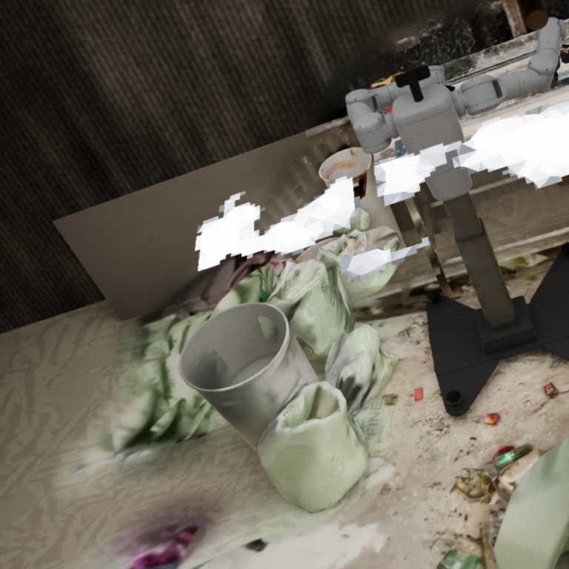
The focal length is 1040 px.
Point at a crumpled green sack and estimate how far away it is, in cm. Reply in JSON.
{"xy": [361, 361], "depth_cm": 437.3}
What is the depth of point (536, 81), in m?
3.719
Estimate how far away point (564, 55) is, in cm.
407.3
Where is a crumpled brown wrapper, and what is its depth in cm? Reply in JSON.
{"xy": [476, 478], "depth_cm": 388.9}
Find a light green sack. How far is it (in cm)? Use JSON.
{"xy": [310, 449], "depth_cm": 399.5}
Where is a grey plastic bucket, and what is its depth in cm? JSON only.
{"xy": [223, 367], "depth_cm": 447.5}
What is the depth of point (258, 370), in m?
4.493
